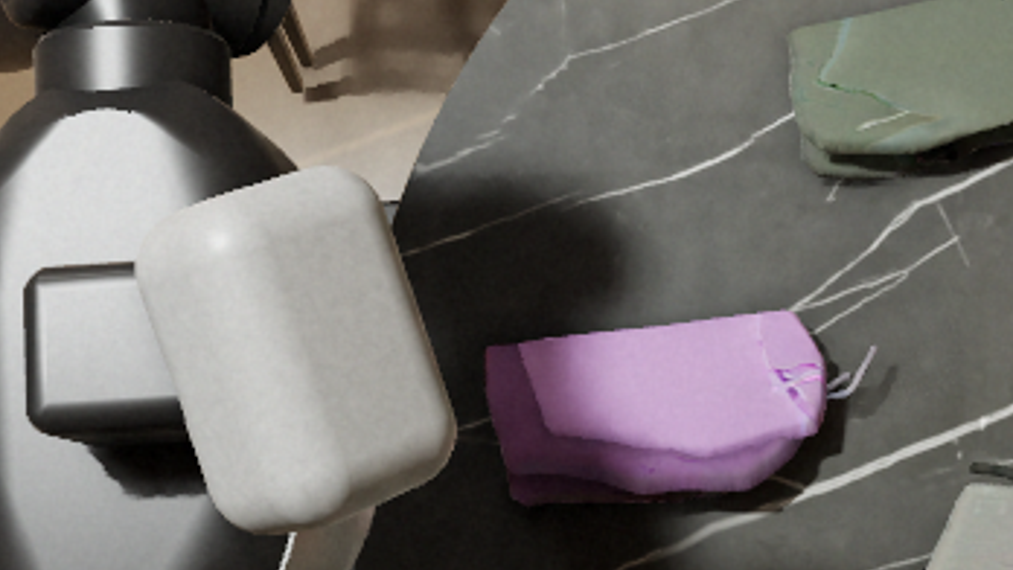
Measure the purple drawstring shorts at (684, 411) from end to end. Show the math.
Actual size ≈ 26.9 cm
Opposite edges: (498, 433), (855, 391)
Size in the image = √((855 − 498)² + (433 − 391)²) = 359 px
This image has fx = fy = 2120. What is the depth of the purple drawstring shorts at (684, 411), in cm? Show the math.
Depth = focal length × actual size / size in the image = 2120 × 26.9 / 359 = 158.9 cm
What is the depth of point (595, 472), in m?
1.570
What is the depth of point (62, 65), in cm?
108.6
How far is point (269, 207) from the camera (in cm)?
92.2
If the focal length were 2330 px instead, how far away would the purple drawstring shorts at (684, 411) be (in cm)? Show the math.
Depth = focal length × actual size / size in the image = 2330 × 26.9 / 359 = 174.6 cm
